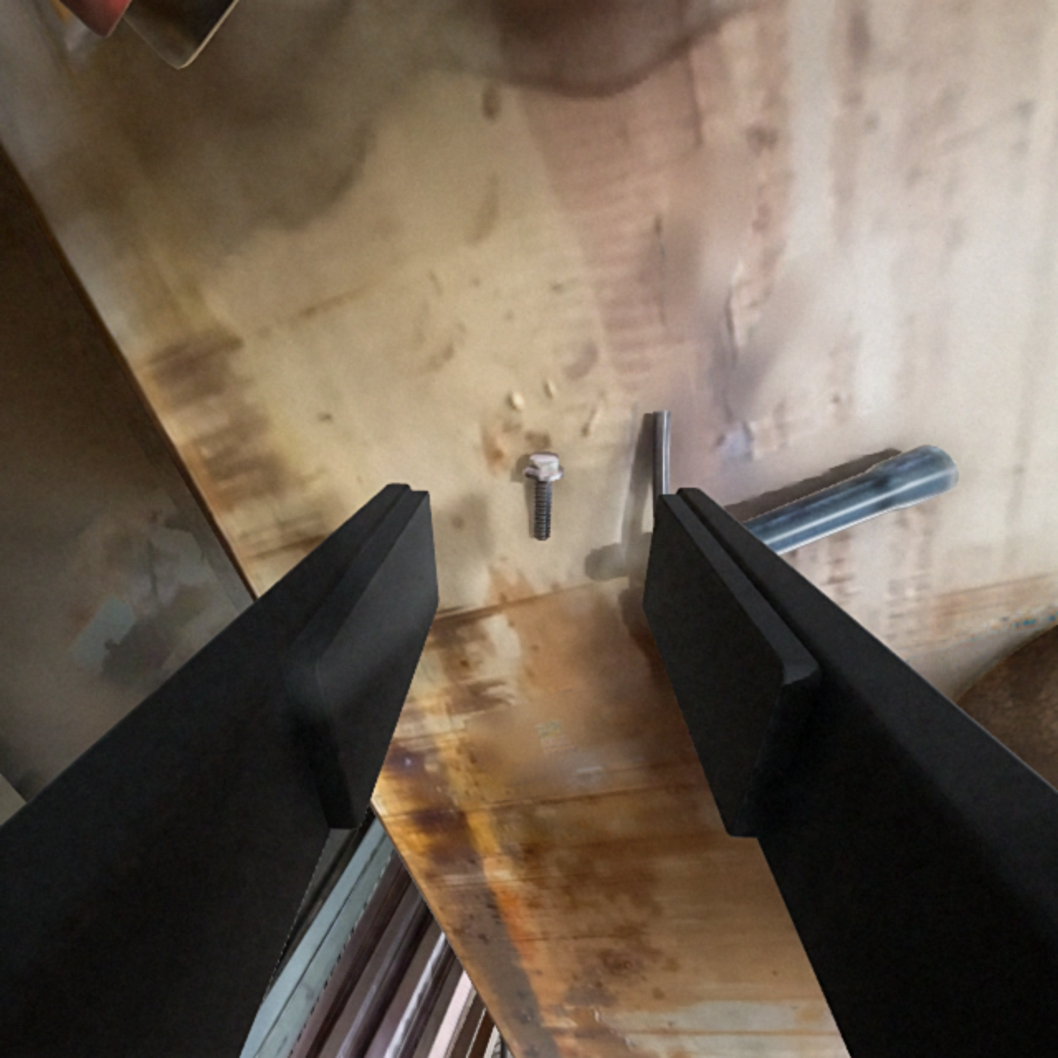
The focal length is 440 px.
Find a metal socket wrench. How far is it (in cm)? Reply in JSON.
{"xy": [918, 486], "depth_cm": 11.2}
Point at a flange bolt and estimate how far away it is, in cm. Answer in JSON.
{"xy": [543, 470], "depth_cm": 12.8}
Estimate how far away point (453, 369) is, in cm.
13.2
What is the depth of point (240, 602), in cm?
138.5
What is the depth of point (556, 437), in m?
0.14
